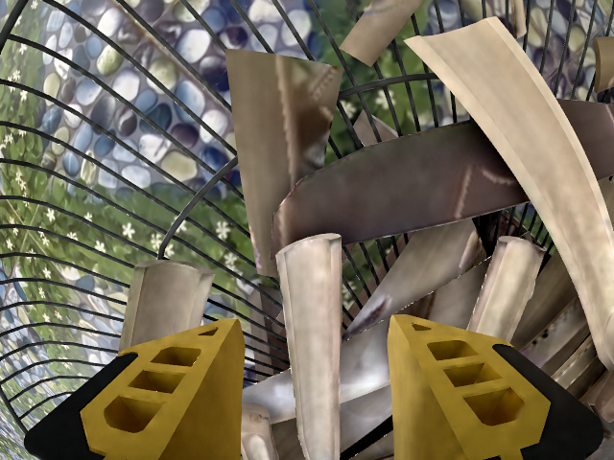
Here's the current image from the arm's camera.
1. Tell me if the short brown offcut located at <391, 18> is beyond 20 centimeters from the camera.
No.
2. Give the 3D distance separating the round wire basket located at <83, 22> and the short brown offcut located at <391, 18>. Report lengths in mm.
Around 96 millimeters.
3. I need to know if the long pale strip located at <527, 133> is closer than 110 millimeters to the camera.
Yes.
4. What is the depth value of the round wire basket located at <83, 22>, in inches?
Around 2.5 inches.
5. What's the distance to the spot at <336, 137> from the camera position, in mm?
Around 360 millimeters.
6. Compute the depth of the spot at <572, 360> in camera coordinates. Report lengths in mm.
Around 111 millimeters.
